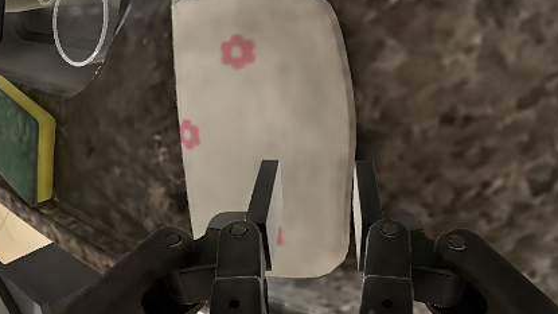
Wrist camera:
Query: What's the z-distance of the green sponge from the camera?
Result: About 26.5 cm.
Query: How far is the green sponge displaced sideways from the gripper fingers?
Result: Left 23.6 cm.
Query: For alignment with point (46, 174), what lateral step should the arm take?
Result: Left 22.2 cm.
